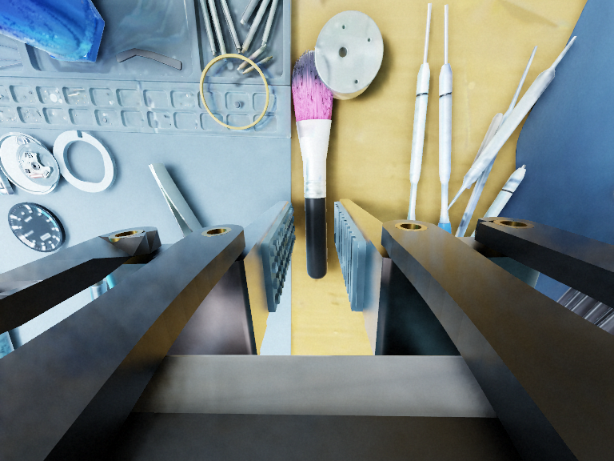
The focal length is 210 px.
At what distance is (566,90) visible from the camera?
97 millimetres

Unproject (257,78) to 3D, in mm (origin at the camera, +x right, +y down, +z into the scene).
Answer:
(-24, -74, 101)

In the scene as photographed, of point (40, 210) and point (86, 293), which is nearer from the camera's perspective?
point (40, 210)

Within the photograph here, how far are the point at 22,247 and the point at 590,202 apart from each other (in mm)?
331

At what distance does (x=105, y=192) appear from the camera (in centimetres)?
12.2

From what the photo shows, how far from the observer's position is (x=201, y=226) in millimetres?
125

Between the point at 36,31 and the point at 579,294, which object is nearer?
the point at 36,31

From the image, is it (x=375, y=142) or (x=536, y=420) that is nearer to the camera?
(x=536, y=420)

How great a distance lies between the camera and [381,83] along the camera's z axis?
0.333 feet

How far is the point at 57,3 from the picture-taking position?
80 mm

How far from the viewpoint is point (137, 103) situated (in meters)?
0.107

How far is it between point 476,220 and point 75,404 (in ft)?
0.515

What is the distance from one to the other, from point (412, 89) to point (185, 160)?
123 mm

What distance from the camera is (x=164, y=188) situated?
0.109 meters

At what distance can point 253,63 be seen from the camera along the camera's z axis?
9.4 centimetres

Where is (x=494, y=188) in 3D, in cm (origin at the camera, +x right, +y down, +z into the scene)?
(10.3, -2.3, 11.5)

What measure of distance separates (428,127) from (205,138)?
4.59 inches
